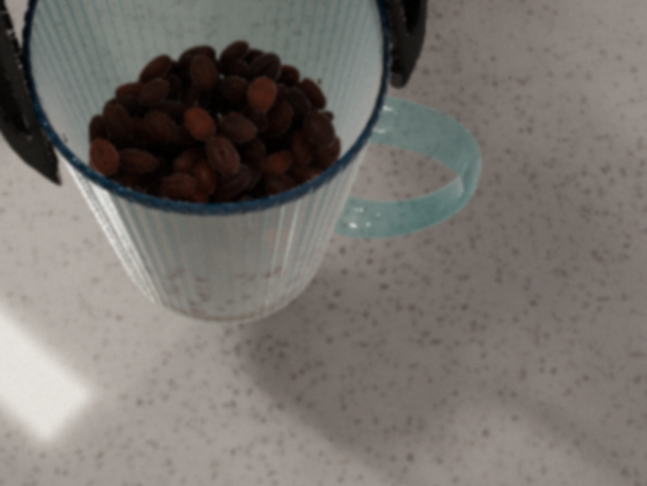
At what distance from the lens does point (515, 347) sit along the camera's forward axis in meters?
0.380

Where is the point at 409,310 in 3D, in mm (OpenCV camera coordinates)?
(37, 28, 383)

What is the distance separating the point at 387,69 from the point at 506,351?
8.11 inches

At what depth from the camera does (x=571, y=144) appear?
41.6 cm

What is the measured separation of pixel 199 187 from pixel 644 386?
0.738ft

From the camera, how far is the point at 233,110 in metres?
0.261

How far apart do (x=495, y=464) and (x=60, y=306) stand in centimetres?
19.0

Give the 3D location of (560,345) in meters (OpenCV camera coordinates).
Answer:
(0.100, 0.043, 0.382)

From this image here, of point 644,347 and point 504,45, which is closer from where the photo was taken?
point 644,347

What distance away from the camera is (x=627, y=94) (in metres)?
0.428

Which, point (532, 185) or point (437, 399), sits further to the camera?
point (532, 185)

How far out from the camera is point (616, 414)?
37.3cm

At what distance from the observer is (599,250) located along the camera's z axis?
399 mm

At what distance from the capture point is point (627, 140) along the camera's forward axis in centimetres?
41.9

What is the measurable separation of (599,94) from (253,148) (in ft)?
0.759

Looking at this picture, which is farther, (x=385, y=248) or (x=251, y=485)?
(x=385, y=248)

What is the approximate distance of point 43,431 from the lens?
355 mm
